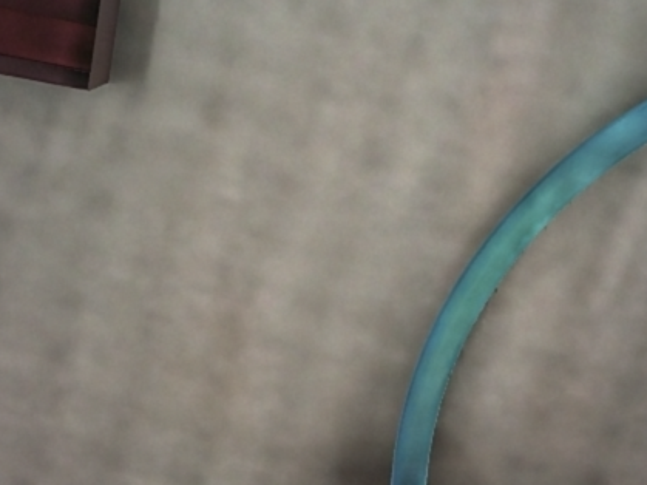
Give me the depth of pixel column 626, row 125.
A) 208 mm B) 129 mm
B
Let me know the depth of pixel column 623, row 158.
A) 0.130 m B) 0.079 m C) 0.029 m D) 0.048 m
A
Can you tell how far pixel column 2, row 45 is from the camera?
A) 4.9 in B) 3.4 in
A
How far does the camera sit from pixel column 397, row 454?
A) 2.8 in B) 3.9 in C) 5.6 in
C
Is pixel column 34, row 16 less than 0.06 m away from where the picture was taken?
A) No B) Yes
A
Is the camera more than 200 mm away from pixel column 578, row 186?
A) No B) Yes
A
